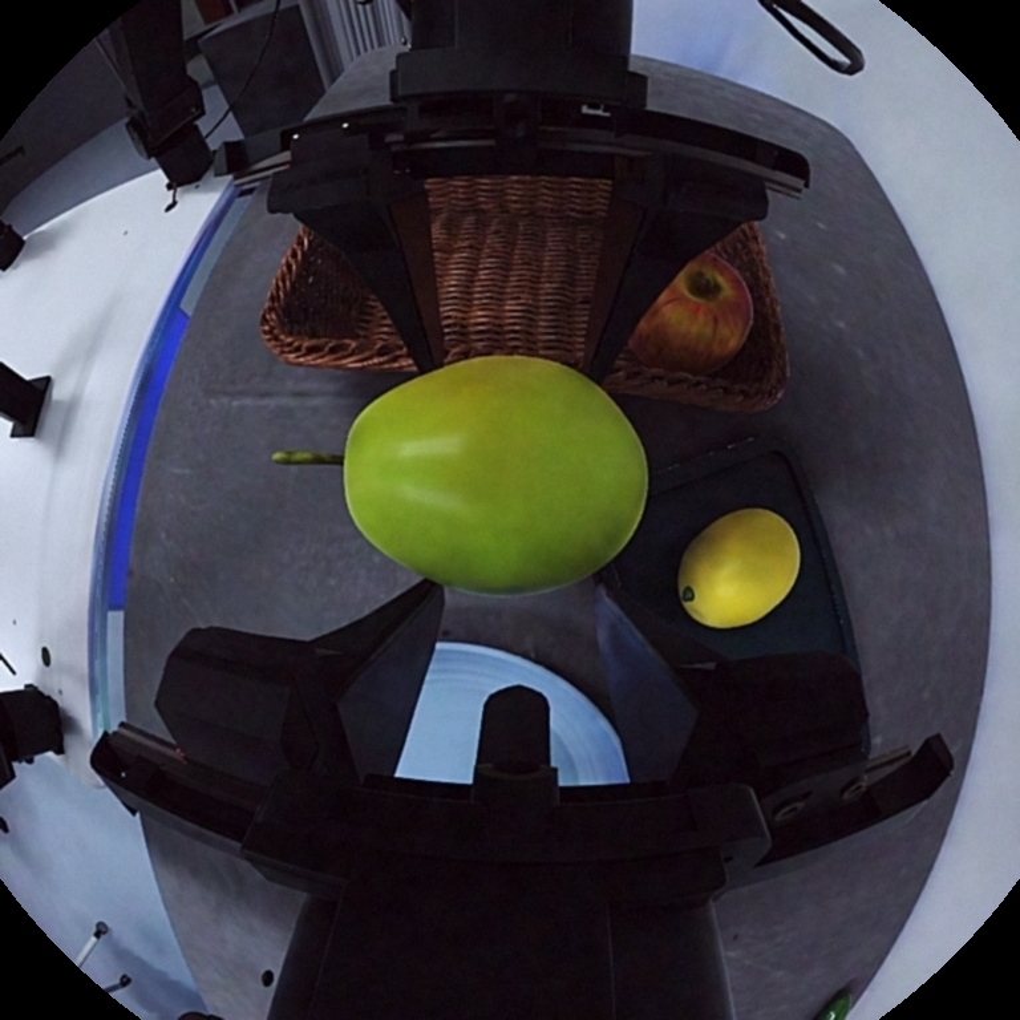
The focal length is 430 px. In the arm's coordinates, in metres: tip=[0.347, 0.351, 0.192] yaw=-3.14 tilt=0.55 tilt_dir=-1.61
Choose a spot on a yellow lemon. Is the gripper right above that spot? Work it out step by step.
Yellow lemon: pixel (713, 571)
Going straight down, the gripper lands at: (513, 591)
Offset right in the picture: about 0.091 m
Offset up in the picture: about 0.011 m
Picture right, in the arm's axes = (cos(yaw), sin(yaw)) = (cos(-3.14), sin(-3.14)) = (-1.000, -0.002)
Picture up, in the arm's axes = (-sin(yaw), cos(yaw)) = (0.002, -1.000)
Move = offset right * picture right + offset up * picture up = 0.091 * (-1.000, -0.002) + 0.011 * (0.002, -1.000) = (-0.091, -0.011) m
Goal = tip + move = (0.347, 0.351) + (-0.091, -0.011) = (0.256, 0.340) m
Distance to move = sqrt((-0.091)^2 + (-0.011)^2) = 0.092 m
Lined up (within 0.02 m)? 0.092 >= 0.02, so no
